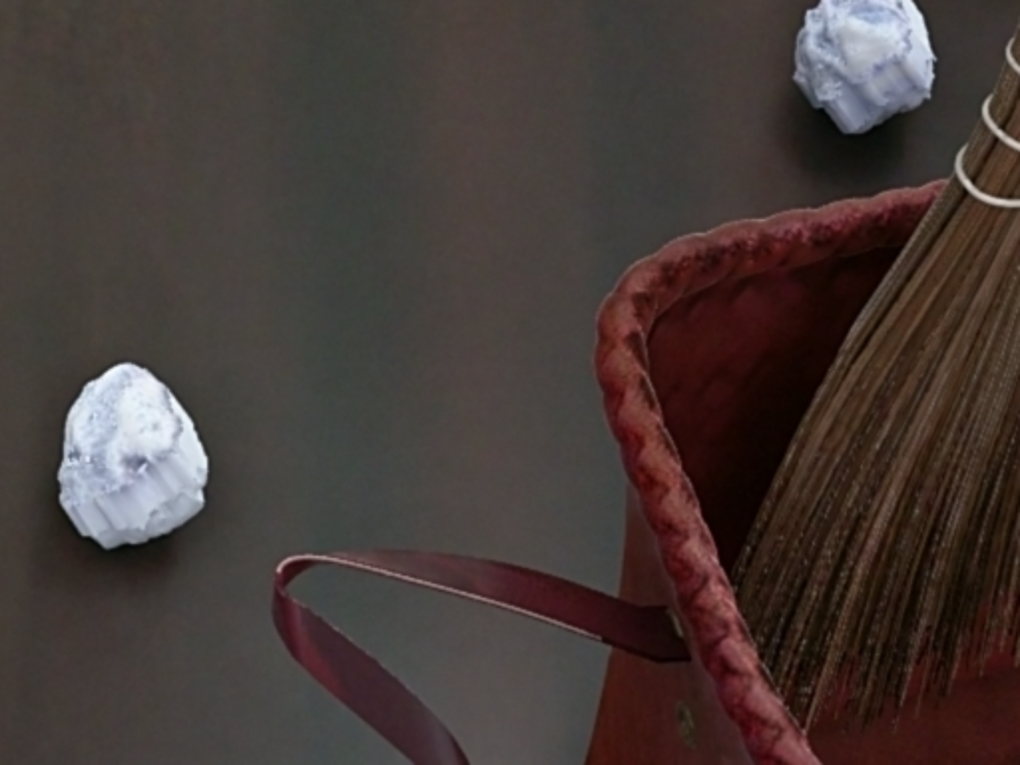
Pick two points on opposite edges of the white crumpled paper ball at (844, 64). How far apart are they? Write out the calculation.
Physical span ≈ 4.0 cm
Opposite edges: (804, 94), (918, 11)
Span in pixels = √((918 − 804)² + (94 − 11)²) = 141 px
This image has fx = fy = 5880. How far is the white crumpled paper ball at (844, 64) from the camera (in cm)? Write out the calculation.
Depth = focal length × physical span ÷ span in pixels = 5880 × 4.0 ÷ 141 = 166.8 cm
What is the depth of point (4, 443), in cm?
160.0
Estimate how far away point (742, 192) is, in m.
1.684
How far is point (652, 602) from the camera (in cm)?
143.0
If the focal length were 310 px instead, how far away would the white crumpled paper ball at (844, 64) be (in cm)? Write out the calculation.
Depth = focal length × physical span ÷ span in pixels = 310 × 4.0 ÷ 141 = 8.8 cm
